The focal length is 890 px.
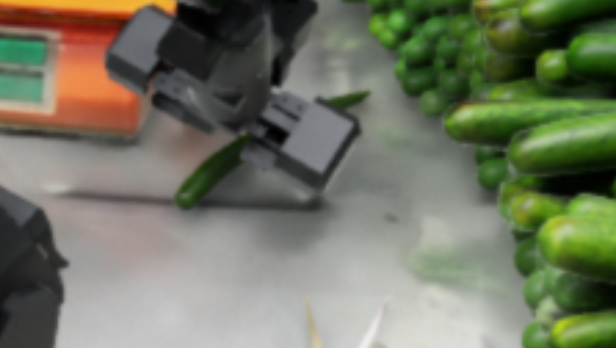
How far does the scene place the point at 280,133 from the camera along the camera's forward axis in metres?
0.63

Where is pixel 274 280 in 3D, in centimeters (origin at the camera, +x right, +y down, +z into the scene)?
(-2.4, 7.7, 63.4)

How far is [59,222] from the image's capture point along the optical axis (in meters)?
0.68

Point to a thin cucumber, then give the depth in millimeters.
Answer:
(227, 161), 722 millimeters

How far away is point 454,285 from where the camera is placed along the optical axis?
0.64 metres

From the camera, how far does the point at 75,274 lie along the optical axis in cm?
63.1

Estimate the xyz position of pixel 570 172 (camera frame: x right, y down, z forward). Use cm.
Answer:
(15.7, 0.0, 54.3)

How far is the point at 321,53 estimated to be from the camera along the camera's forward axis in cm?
92.5

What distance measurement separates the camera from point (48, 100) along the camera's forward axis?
754 mm

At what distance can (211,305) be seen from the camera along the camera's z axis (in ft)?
2.00

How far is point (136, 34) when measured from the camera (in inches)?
24.89
